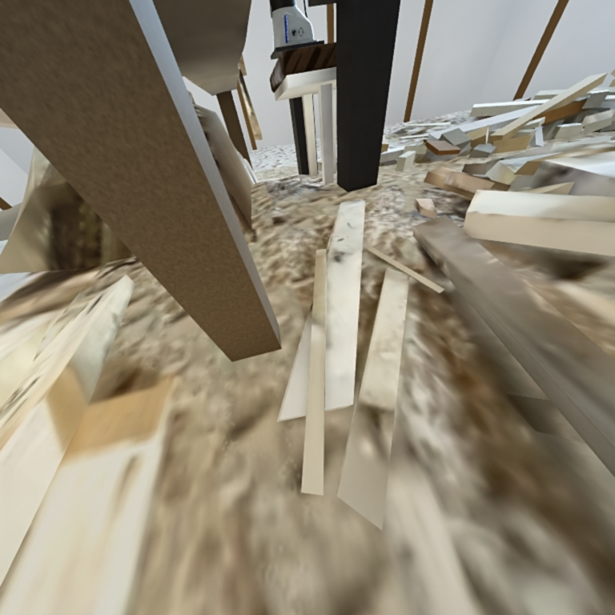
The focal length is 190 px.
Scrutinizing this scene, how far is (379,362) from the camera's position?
240mm

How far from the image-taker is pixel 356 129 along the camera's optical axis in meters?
0.578

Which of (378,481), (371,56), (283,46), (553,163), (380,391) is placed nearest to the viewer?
(378,481)

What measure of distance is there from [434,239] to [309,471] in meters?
0.423

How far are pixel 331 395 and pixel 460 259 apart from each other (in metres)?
0.303

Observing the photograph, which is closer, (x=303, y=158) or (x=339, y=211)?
(x=339, y=211)

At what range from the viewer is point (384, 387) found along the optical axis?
0.720 feet

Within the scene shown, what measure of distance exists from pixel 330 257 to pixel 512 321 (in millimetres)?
290

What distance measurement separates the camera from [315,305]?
302 mm

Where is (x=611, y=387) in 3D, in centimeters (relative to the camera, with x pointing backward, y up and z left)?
(-16.3, -6.9, -26.1)

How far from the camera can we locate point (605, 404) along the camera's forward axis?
0.158m

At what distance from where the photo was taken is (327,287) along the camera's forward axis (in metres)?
0.342

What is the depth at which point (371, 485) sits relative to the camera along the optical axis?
0.165 m

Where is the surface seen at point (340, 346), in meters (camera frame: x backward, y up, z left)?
(-0.259, -0.053, -0.045)

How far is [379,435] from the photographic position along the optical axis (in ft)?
0.620

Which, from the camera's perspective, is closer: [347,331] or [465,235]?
[347,331]

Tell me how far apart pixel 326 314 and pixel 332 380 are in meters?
0.104
